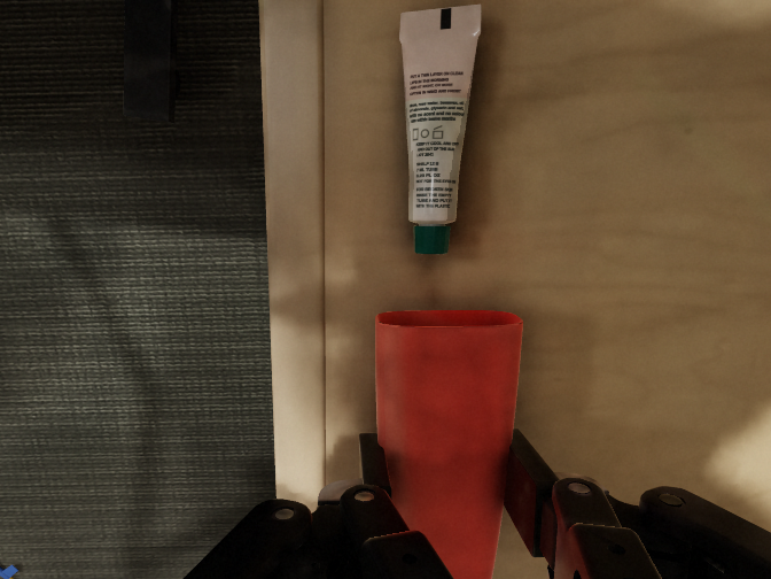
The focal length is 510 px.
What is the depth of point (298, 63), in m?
0.151
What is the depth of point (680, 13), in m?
0.149
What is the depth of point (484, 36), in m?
0.151
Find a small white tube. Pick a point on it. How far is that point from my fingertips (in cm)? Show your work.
Where the fingertips would meet: pixel (437, 457), depth ≈ 16.7 cm
Small white tube: pixel (448, 72), depth ≈ 14.5 cm
Ahead = object depth - fingertip depth = 14.5 - 16.7 = -2.2 cm
Right of the fingertips ≈ 0.0 cm
Down from the fingertips ≈ -11.6 cm
Total distance = √(ahead² + right² + down²) = √((-2.2)² + 0.0² + (-11.6)²) = 11.8 cm
